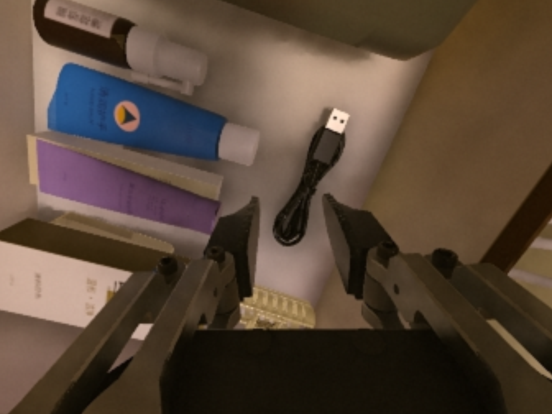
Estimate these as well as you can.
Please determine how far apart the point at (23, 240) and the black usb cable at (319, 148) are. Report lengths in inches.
Approximately 7.6 inches.
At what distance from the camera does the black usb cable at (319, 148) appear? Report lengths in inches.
Approximately 6.8 inches.
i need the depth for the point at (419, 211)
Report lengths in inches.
Approximately 5.8 inches.
